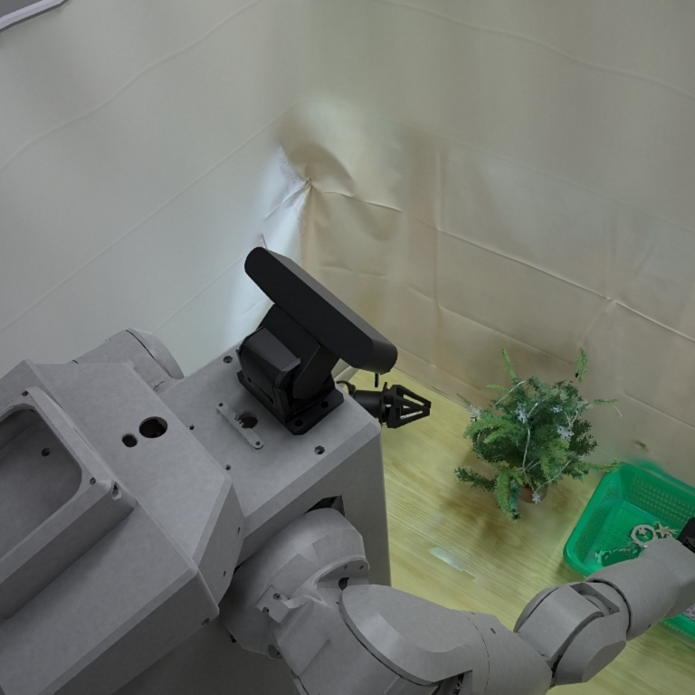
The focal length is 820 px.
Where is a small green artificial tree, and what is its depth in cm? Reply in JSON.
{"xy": [553, 459], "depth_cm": 148.3}
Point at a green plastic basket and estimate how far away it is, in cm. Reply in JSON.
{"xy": [614, 499], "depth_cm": 168.0}
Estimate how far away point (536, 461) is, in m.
1.486
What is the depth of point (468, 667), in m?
0.782
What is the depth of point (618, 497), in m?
1.683
